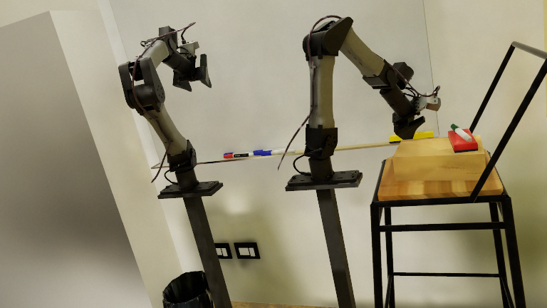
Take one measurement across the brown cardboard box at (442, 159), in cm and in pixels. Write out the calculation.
Physical size ~ 22.9 cm
Endpoints: (393, 162), (484, 157)
Apparent size = sqrt((484 - 393)**2 + (162 - 157)**2) = 91 px
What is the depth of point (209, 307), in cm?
181.0
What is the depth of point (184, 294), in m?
1.953
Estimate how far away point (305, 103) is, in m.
1.509
